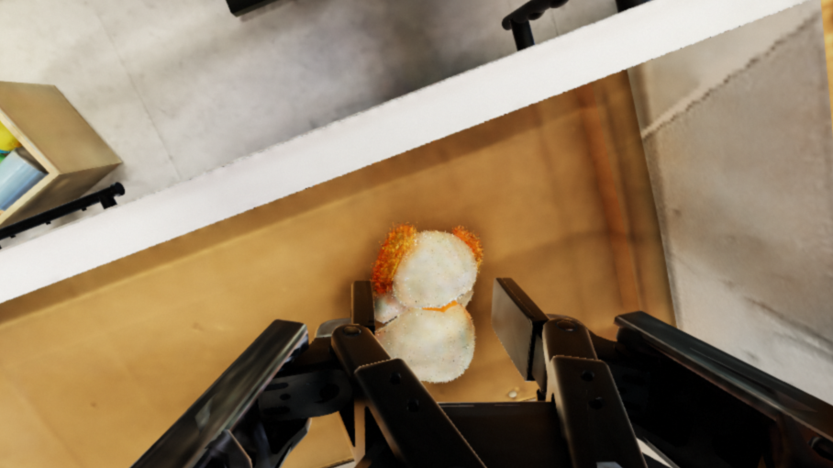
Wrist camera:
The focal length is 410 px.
In which lateral direction, left or right, does the spot at x=41, y=339 sit relative to the gripper?
=> left
In gripper coordinates, how is the spot at x=536, y=257 offset from the fingertips in centimeters?
=> 4.9 centimetres right, 1.2 centimetres up and 1.6 centimetres forward
How far should the end effector advance along its axis to be level with the spot at x=41, y=339 in centimeters?
=> 1.3 centimetres
Report the spot at x=41, y=339's offset above or below the gripper's aim line in the tool frame. Give it in centimeters.
=> 2.6 centimetres down
Fingertips to the spot at x=653, y=296, what's the distance in centimeters?
=> 10.1 centimetres
